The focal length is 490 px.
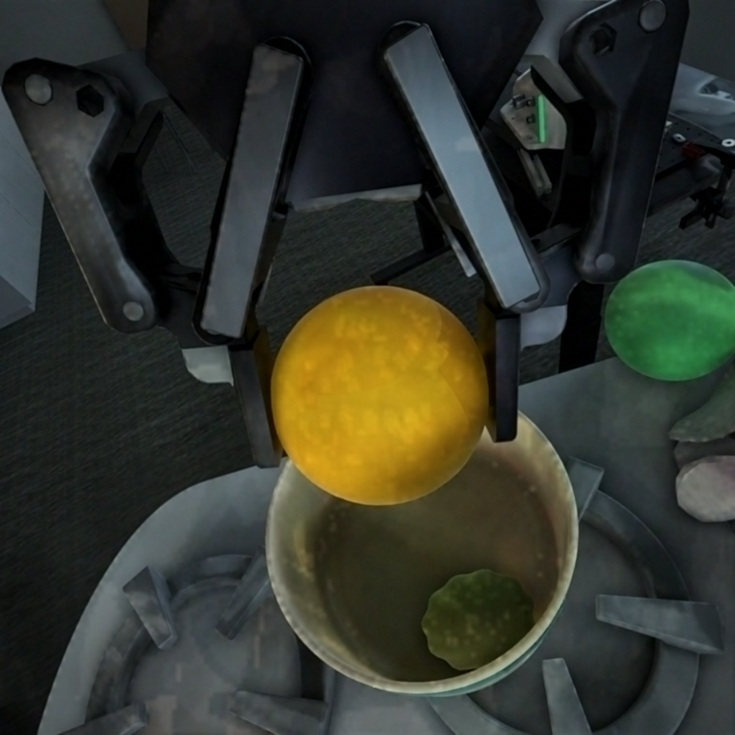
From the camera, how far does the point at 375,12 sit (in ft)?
0.324

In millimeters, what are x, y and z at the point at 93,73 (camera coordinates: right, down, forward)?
(-55, -59, 99)

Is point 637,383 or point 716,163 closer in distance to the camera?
point 637,383

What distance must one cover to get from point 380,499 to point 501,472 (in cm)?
13.8

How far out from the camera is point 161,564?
30.5 cm

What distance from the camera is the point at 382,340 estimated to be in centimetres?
12.1

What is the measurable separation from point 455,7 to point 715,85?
1.132m

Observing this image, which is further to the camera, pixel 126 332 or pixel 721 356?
pixel 721 356

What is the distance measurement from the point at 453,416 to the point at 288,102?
0.079 m

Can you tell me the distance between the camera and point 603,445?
0.910 feet

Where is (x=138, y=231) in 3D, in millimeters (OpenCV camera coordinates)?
(-62, -37, 132)

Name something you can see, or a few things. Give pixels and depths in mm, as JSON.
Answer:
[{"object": "green ball", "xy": [659, 325], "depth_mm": 252}]

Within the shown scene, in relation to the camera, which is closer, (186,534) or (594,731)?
(594,731)

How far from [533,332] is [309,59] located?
82 millimetres

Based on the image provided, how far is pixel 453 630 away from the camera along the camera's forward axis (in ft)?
0.599

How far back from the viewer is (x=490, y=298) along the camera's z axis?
0.133m

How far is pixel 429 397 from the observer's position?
120 millimetres

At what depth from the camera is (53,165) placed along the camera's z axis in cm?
10.5
